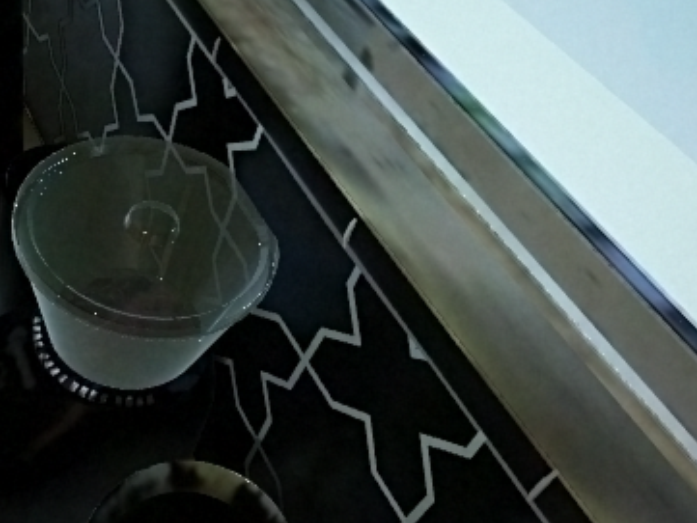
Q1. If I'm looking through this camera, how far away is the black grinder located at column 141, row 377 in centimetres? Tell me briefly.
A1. 46.5 centimetres, roughly.

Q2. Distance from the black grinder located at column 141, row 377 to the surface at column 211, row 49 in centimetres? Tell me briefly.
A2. Just about 21.2 centimetres.

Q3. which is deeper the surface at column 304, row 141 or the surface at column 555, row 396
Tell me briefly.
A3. Farther: the surface at column 304, row 141

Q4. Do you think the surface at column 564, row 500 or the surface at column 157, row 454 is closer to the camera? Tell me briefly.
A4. The surface at column 564, row 500, I think.

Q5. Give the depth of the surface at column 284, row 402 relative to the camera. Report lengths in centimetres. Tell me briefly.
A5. 51.2 centimetres.

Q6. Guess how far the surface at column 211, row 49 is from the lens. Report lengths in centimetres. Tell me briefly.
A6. About 49.4 centimetres from the camera.

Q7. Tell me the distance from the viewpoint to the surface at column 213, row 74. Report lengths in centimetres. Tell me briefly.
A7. Close to 50.5 centimetres.

